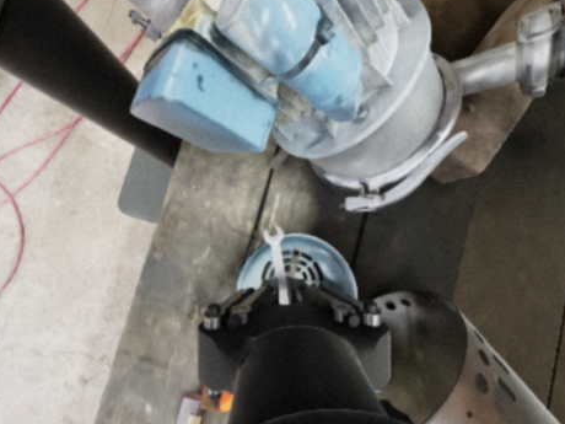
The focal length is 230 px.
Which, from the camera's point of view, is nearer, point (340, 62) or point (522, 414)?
point (340, 62)

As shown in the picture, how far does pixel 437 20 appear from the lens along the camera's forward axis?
378 mm

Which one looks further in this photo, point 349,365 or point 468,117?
point 468,117

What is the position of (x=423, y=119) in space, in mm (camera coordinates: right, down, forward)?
(125, -85, 216)

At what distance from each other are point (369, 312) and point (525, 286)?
15.21 inches

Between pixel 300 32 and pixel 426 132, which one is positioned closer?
pixel 300 32

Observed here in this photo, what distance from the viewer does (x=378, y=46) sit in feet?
0.541

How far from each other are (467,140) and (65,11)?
540 millimetres

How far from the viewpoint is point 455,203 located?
35.8 cm

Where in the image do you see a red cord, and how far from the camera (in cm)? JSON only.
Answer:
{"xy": [22, 229], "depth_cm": 114.1}

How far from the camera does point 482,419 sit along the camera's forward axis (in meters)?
0.171

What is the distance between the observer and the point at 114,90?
0.380 m

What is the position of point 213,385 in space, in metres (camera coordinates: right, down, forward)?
(-0.032, 0.075, 0.101)

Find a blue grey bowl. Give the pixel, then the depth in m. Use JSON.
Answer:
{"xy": [335, 264], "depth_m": 0.325}

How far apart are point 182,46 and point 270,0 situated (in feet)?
0.145

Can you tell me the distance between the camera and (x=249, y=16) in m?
0.089

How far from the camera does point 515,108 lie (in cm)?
29.5

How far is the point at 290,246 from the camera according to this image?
13.38 inches

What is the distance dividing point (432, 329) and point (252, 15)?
37.2 centimetres
